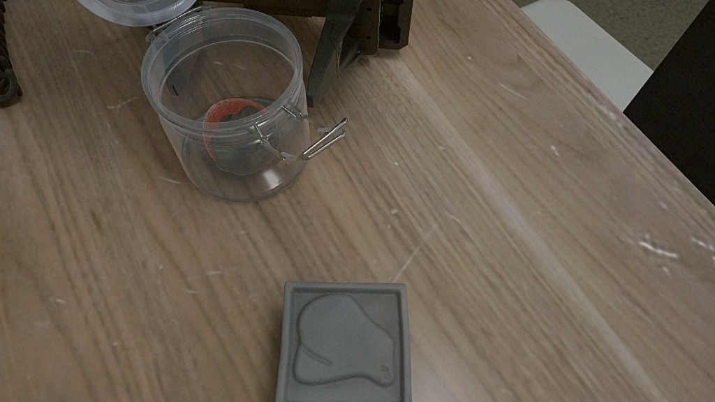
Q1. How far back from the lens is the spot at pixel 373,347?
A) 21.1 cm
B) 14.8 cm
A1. A)

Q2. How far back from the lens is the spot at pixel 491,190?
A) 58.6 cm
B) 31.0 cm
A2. B)

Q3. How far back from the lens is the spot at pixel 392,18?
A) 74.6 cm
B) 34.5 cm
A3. B)

